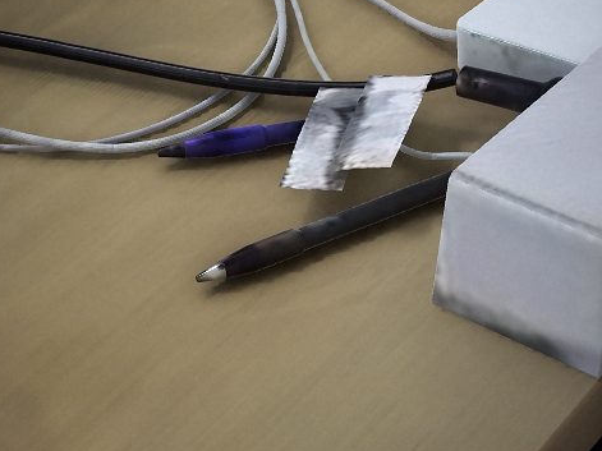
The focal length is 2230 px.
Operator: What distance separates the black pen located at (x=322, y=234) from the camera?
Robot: 88.4 cm.
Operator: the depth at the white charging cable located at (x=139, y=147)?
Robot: 94.3 cm.
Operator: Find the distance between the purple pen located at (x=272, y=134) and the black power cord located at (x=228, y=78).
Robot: 4.4 cm.
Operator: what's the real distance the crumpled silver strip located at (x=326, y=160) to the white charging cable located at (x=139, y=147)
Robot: 8.6 cm.
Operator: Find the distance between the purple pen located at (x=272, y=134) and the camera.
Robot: 93.9 cm.
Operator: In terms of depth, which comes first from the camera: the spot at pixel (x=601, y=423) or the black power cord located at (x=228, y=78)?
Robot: The spot at pixel (x=601, y=423).
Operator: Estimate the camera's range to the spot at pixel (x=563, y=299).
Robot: 82.0 cm.
